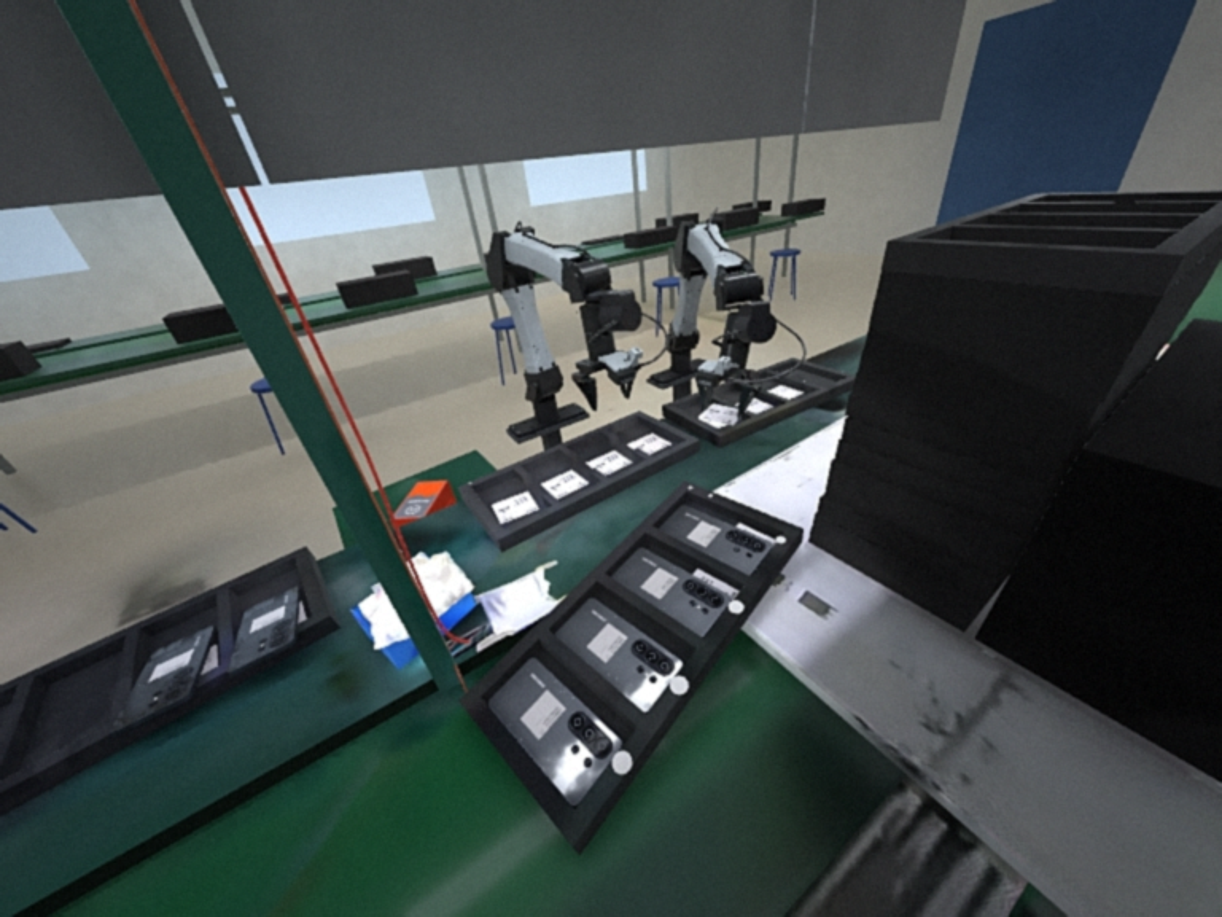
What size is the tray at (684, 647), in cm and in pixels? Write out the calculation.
True size ≈ 48.2 cm
Opposite edges: (518, 779), (720, 495)
Size in pixels = √((720 - 518)² + (779 - 495)²) = 349 px
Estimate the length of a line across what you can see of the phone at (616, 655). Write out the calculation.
True size ≈ 7.4 cm
Opposite edges: (600, 674), (638, 630)
Size in pixels = √((638 - 600)² + (674 - 630)²) = 58 px
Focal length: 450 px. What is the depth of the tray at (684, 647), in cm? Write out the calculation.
Distance from the camera = focal length · true size / size in pixels = 450 · 48.2 / 349 = 62.1 cm
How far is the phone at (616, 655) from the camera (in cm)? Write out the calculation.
Distance from the camera = focal length · true size / size in pixels = 450 · 7.4 / 58 = 57.4 cm
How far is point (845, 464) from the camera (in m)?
0.62
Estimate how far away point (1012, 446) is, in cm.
46.9
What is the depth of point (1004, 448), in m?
0.47
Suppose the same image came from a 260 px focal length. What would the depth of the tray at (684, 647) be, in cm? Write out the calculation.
Distance from the camera = focal length · true size / size in pixels = 260 · 48.2 / 349 = 35.9 cm
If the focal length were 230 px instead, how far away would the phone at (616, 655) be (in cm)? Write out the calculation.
Distance from the camera = focal length · true size / size in pixels = 230 · 7.4 / 58 = 29.3 cm
